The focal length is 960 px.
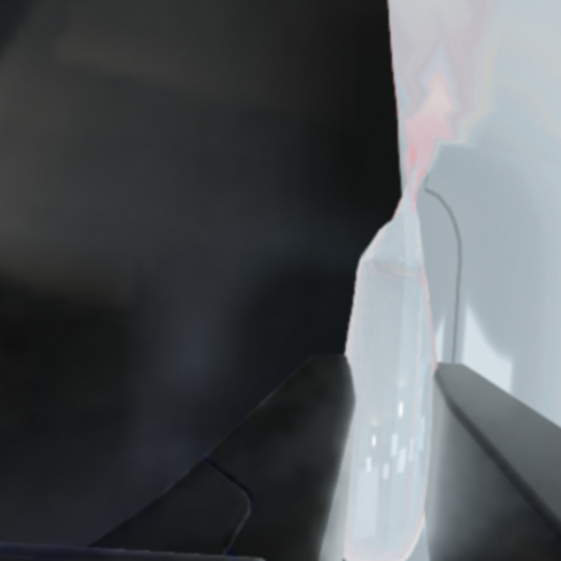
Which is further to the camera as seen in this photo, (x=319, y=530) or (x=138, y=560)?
(x=319, y=530)

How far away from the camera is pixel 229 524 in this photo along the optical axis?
0.065 metres

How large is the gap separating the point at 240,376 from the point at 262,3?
0.163 feet

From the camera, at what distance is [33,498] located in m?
0.121

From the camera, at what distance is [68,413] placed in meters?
0.121

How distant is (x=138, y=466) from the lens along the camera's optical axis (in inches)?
4.94

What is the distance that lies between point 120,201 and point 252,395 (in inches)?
1.24

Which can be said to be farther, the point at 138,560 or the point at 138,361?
the point at 138,361

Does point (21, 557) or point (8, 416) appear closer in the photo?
point (21, 557)

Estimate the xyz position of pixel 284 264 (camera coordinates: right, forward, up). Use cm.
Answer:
(0.1, 12.9, 0.2)

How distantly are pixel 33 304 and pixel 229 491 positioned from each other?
5.6cm

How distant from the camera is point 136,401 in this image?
0.124 m

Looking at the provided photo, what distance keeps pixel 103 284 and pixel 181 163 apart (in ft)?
0.060

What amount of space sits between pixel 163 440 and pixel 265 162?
3.8 centimetres

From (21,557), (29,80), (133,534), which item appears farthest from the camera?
(29,80)

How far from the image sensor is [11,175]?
115mm

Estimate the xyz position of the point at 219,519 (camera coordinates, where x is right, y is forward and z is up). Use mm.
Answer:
(-4, 65, -16)

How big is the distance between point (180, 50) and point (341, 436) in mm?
61

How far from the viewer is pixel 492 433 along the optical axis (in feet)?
0.278

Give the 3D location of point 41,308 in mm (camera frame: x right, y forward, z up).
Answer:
(-29, 118, -3)

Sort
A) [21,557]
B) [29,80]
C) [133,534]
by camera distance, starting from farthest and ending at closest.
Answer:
[29,80]
[133,534]
[21,557]

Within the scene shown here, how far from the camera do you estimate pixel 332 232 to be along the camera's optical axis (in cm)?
13.1

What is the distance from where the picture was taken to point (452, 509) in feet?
0.299
